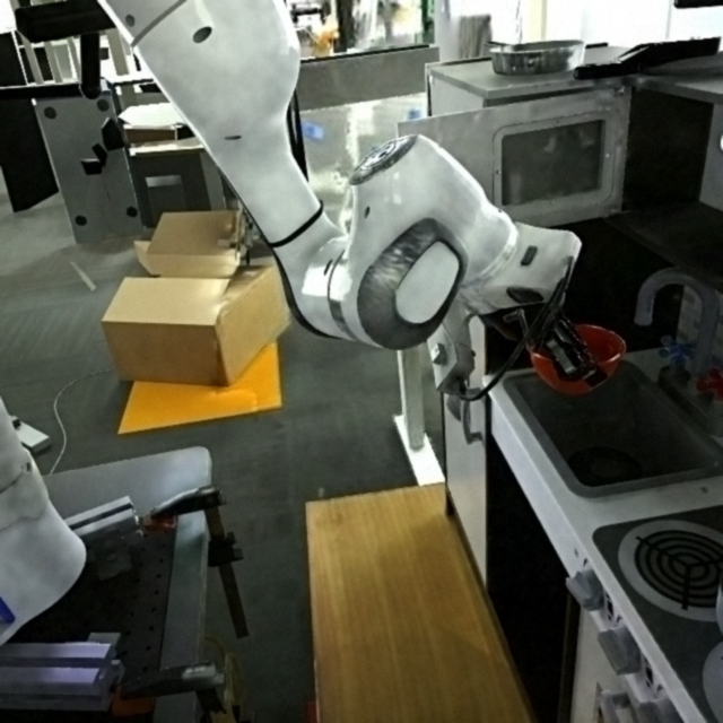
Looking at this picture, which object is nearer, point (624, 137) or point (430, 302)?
point (430, 302)

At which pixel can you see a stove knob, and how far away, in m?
(586, 591), 0.637 m

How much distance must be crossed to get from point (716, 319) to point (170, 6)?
0.630 metres

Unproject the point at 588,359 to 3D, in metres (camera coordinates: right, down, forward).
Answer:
(0.228, -0.002, 0.663)

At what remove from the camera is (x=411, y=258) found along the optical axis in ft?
1.703

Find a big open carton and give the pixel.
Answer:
[216, 331]

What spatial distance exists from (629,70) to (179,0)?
492 mm

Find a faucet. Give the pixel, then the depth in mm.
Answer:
[714,306], 724 mm

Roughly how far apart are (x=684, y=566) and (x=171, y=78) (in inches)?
22.89

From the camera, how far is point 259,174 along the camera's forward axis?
1.867ft

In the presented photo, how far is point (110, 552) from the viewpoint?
2.672 ft

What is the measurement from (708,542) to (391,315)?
0.372 m

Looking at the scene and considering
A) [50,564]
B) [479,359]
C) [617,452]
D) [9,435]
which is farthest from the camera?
[479,359]

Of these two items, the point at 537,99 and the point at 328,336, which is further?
the point at 537,99

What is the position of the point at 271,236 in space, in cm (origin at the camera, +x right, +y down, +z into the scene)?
(-8.3, -11.5, 60.4)

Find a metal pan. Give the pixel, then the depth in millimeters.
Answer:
(513, 60), 785 millimeters

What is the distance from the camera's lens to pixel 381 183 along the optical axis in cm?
52.7

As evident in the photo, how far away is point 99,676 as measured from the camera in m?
0.643

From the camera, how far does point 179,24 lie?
16.66 inches

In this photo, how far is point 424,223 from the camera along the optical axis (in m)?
0.532

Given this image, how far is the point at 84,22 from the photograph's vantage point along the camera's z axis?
77.4 centimetres
